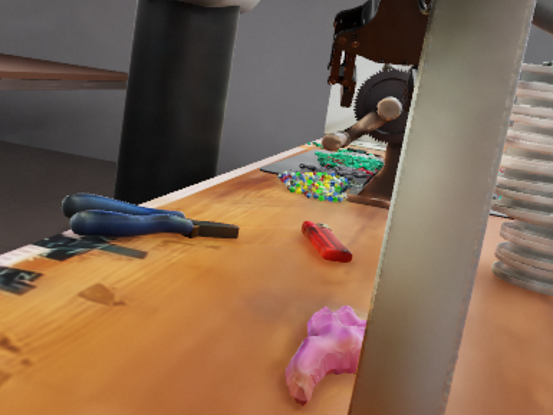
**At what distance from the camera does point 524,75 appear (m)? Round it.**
0.55 m

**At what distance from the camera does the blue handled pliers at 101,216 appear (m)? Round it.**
0.49 m

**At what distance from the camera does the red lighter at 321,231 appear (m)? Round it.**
0.59 m

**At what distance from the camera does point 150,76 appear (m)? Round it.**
0.91 m

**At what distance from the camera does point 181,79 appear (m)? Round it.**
0.91 m

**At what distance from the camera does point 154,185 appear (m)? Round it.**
0.93 m

